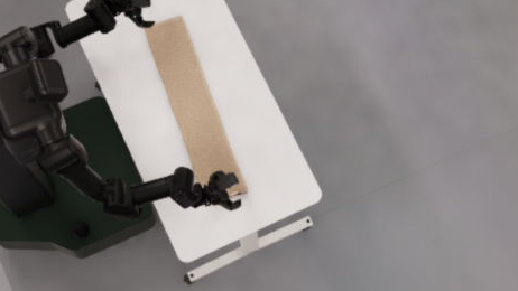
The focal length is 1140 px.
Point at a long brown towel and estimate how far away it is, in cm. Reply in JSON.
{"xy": [194, 101], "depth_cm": 447.2}
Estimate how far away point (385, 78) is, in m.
5.324
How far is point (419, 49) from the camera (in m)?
5.365
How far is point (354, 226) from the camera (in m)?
5.105
